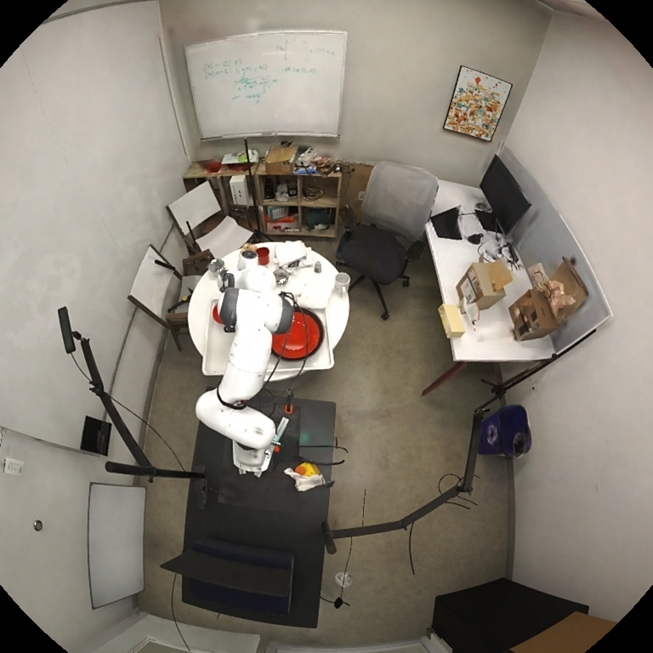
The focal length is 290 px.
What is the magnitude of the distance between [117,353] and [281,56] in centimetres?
234.0

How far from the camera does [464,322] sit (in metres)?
1.53

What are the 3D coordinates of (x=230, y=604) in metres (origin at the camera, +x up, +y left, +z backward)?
(-1.030, 0.354, -0.659)

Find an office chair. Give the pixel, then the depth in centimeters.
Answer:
(374, 244), 209.4 centimeters

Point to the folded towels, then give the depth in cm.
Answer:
[291, 248], 164.1 cm

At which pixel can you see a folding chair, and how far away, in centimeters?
(156, 275), 174.6 centimeters

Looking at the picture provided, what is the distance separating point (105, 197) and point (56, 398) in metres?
1.12

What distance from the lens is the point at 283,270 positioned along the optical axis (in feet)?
5.20

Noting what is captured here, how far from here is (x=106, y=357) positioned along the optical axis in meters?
1.37

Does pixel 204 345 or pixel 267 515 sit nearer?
pixel 267 515

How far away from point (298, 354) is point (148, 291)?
1.16m

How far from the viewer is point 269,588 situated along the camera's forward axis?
569 millimetres

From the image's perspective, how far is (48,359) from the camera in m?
0.90

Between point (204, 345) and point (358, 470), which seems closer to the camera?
point (204, 345)

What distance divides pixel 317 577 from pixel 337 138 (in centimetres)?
286.2

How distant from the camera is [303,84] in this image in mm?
1611

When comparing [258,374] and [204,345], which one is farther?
[204,345]

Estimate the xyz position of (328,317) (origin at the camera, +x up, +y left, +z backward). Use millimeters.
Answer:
(47, -11, -1512)

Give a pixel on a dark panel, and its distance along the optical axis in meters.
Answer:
[258,582], 0.601 meters

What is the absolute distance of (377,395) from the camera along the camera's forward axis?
2.04 m

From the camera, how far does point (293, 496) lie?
0.99 m
